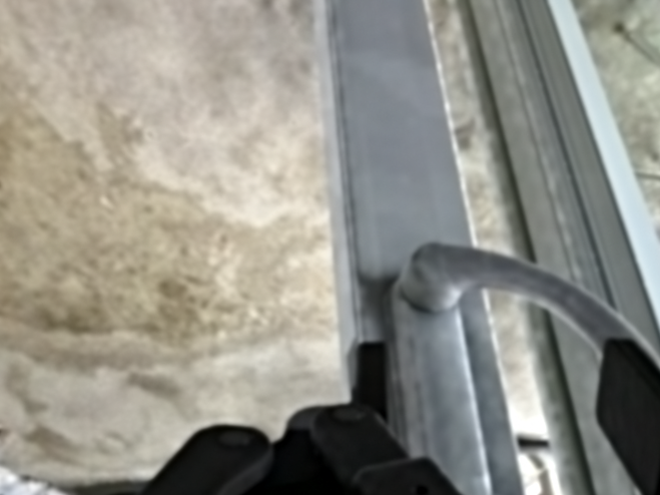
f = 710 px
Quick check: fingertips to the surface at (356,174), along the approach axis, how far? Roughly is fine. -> Around 16 centimetres to go.
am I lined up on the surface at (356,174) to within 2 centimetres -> No.
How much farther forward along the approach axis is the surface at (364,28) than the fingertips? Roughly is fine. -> Approx. 24 centimetres.
